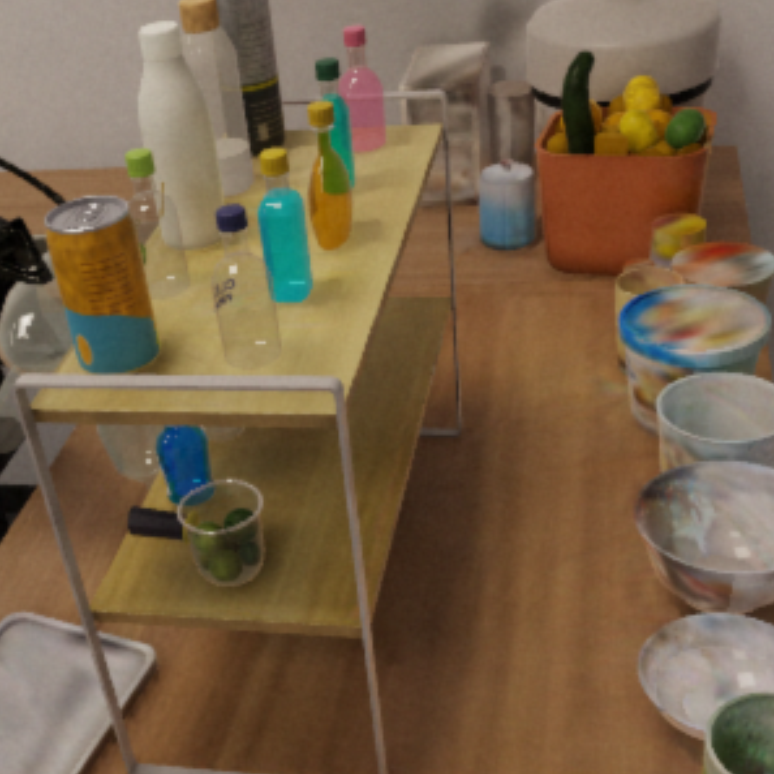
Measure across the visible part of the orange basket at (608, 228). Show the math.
Physical size ~ 19.5 cm
Edge pixels: (539, 193), (703, 190)
Apparent size = sqrt((703 - 539)**2 + (193 - 190)**2) = 164 px
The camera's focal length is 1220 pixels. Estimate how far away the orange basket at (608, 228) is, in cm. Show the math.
Depth = focal length * physical size / apparent size = 1220 * 19.5 / 164 = 145.1 cm
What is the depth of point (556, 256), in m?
1.577
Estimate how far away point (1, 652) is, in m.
1.116
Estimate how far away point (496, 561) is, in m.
1.143
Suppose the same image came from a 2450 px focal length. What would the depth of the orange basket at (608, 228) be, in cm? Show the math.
Depth = focal length * physical size / apparent size = 2450 * 19.5 / 164 = 291.3 cm
